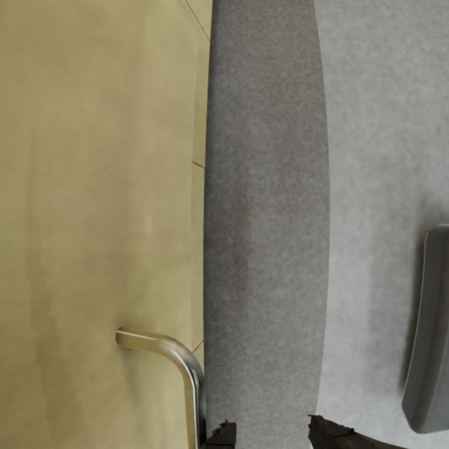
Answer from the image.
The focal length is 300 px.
remaining stroke from the fingertips to the spot at column 158, row 3 ... 11 mm
required lateral move for the spot at column 158, row 3 ... Left
end effector aim correction toward the spot at column 143, row 255 ... 55 mm left and 74 mm up
end-effector offset to the spot at column 149, row 27 ... 55 mm left, 176 mm up and 7 mm forward
